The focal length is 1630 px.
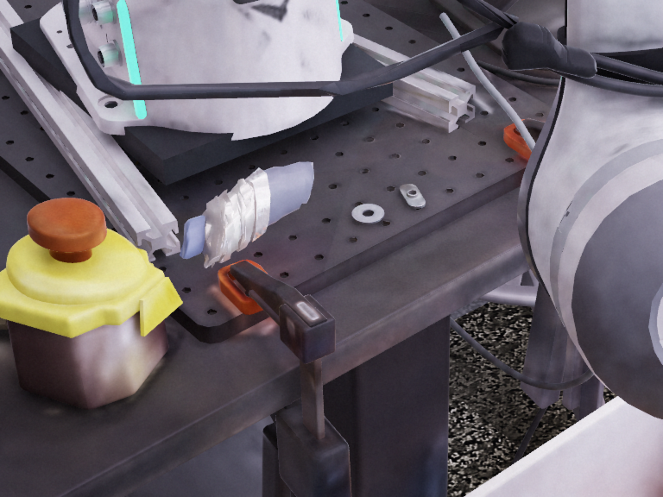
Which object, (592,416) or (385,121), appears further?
(385,121)

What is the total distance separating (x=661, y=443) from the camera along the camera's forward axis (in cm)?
88.8

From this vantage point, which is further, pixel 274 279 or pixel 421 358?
pixel 421 358

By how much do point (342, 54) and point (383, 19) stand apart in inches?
4.74

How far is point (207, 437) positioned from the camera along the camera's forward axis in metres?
0.869

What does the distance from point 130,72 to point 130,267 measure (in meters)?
0.168

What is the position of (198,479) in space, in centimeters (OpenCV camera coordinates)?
(-14.0, 24.3, 170.7)

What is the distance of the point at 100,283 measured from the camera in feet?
2.749

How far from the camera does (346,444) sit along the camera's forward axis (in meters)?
0.899

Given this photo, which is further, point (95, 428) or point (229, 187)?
point (229, 187)

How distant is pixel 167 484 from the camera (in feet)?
5.587

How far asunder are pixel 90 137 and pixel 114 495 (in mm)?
273

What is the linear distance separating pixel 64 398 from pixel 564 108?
0.348 m

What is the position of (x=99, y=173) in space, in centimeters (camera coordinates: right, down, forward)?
(-14.0, -4.5, 98.0)

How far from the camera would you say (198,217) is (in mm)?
570

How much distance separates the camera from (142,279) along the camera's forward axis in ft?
2.815

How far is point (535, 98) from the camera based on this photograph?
3.522 ft
